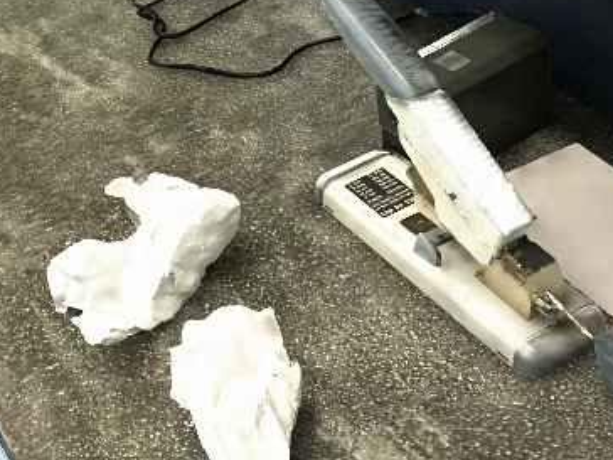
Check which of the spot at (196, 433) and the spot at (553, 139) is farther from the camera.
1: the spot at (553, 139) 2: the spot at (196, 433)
1
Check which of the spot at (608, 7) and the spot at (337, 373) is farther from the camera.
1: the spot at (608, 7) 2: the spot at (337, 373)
1
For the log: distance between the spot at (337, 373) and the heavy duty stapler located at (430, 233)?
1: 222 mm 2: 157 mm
2
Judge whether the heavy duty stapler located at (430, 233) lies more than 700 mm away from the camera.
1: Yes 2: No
1
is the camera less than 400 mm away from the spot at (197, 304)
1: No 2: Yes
1
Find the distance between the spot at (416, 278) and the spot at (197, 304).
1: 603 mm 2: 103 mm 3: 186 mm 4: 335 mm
3
